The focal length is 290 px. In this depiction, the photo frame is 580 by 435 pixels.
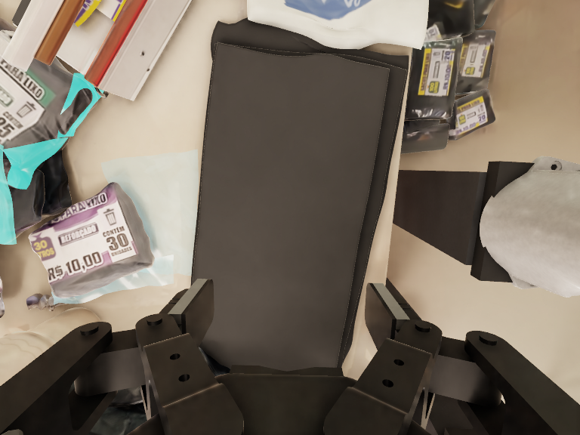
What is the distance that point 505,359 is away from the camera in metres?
0.084

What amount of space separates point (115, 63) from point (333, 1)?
0.276 meters

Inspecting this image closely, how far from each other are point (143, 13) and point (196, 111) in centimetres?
12.1

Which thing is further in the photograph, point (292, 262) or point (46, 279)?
point (46, 279)

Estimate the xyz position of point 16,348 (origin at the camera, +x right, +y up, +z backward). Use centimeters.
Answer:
(-31.9, -15.3, -34.5)

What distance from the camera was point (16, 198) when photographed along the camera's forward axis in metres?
0.397

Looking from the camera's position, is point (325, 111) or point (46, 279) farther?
point (46, 279)

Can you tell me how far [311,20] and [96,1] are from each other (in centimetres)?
24.8

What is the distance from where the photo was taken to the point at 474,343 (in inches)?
3.63

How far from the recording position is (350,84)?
0.381 metres

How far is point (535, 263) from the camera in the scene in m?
0.351

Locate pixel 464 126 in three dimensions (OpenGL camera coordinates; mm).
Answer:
(646, 336, -1088)

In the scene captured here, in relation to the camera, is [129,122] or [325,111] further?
[129,122]

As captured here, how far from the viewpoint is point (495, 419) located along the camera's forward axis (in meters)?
0.088

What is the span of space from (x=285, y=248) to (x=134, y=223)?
21.4 centimetres

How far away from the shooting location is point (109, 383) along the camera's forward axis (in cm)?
9.4

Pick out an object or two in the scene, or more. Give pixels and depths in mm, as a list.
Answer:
- purple label pack [129, 236]: 411 mm
- black pack [430, 142]: 1100 mm

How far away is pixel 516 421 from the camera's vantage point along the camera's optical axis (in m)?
0.073
